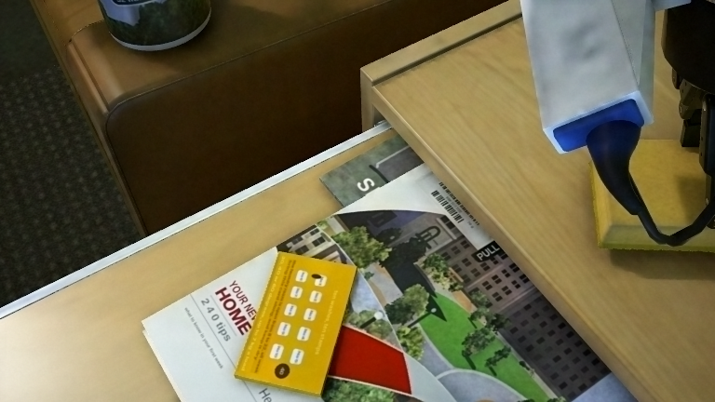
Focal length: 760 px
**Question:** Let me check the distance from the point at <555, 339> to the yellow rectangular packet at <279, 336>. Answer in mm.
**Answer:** About 163 mm, straight-line.

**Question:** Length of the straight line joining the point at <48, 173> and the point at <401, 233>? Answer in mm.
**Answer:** About 1140 mm.

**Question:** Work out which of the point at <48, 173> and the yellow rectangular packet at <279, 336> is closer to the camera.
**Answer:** The yellow rectangular packet at <279, 336> is closer to the camera.

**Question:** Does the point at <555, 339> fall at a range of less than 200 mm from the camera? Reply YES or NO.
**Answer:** NO

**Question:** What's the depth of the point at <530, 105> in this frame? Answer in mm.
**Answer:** It's roughly 521 mm from the lens.

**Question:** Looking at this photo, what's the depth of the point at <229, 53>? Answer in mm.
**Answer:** Maybe 611 mm.

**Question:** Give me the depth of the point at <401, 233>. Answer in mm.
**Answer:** It's 496 mm away.

